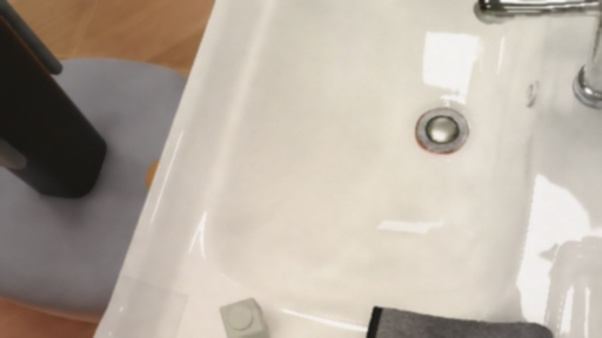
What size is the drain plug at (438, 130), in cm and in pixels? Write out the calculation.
Physical size ≈ 3.4 cm
Edges: (427, 130), (457, 130)
Size in pixels = 457 − 427 = 30 px
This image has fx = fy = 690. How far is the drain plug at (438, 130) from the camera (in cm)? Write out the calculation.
Depth = focal length × physical size / size in pixels = 690 × 3.4 / 30 = 78.2 cm
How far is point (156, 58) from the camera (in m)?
1.739
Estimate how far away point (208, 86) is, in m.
0.716
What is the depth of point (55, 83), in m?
1.179
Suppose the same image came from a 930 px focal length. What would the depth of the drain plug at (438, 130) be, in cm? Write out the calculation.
Depth = focal length × physical size / size in pixels = 930 × 3.4 / 30 = 105.4 cm
